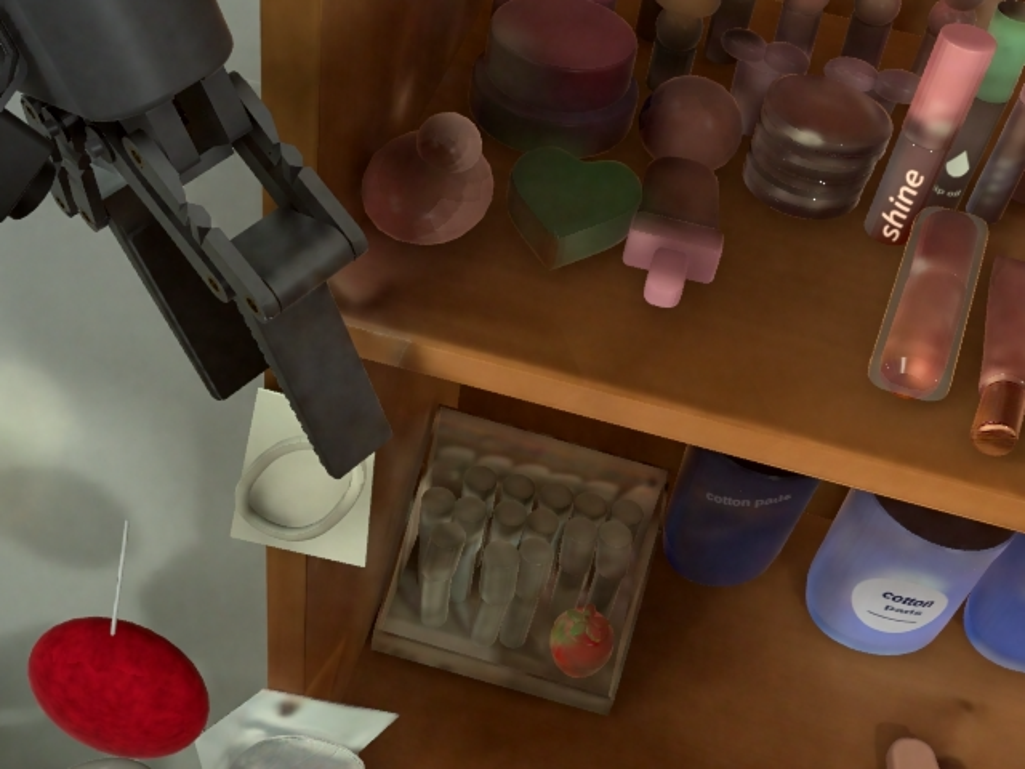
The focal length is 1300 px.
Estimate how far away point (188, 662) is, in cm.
62.1
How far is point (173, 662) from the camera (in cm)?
61.1
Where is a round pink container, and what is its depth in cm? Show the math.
Position in the image: (426, 162)
Edge pixels: (371, 219), (482, 155)
Span in the image = sqrt((482 - 371)**2 + (219 - 155)**2) = 128 px
Actual span ~ 4.7 cm
Distance = focal length * actual span / span in the image = 1300 * 4.7 / 128 = 47.7 cm
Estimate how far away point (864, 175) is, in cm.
53.1
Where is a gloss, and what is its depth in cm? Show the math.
Position in the image: (960, 45)
Edge pixels: (881, 243), (974, 25)
Span in the image = sqrt((974 - 881)**2 + (243 - 25)**2) = 237 px
Actual span ~ 9.4 cm
Distance = focal length * actual span / span in the image = 1300 * 9.4 / 237 = 51.6 cm
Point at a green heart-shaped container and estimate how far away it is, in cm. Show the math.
Position in the image: (538, 194)
Edge pixels: (512, 221), (635, 175)
Span in the image = sqrt((635 - 512)**2 + (221 - 175)**2) = 131 px
Actual span ~ 5.2 cm
Distance = focal length * actual span / span in the image = 1300 * 5.2 / 131 = 51.6 cm
